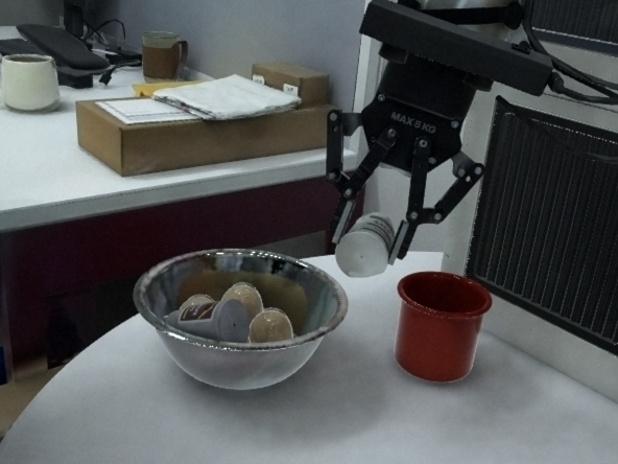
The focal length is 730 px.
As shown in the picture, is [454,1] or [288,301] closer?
[454,1]

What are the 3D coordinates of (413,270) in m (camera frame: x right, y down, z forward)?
(0.135, 0.049, 0.941)

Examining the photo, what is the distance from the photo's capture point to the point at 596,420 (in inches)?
26.47

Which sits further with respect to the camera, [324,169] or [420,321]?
[324,169]

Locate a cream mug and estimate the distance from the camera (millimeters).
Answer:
[34, 92], 1436 millimeters

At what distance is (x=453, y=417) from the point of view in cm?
65.9

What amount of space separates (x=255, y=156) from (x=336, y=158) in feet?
2.367

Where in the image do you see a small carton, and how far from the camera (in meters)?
[267, 72], 1.371 meters

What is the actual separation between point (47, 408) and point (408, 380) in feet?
1.087

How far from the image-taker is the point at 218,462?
0.581 metres

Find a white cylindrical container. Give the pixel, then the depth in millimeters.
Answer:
[365,256], 598 millimeters

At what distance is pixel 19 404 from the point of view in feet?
3.460

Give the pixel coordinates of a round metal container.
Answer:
(267,272)

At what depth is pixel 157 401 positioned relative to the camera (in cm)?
64.6

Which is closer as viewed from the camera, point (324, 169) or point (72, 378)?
point (72, 378)

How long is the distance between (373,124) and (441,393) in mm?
272

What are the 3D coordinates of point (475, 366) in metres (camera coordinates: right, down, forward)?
(0.170, 0.137, 0.741)

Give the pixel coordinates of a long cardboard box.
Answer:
[179,135]

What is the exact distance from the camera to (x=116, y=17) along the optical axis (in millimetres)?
2119

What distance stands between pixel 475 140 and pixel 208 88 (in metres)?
0.687

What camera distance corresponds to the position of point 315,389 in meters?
0.683

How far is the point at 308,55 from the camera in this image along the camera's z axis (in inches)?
56.85
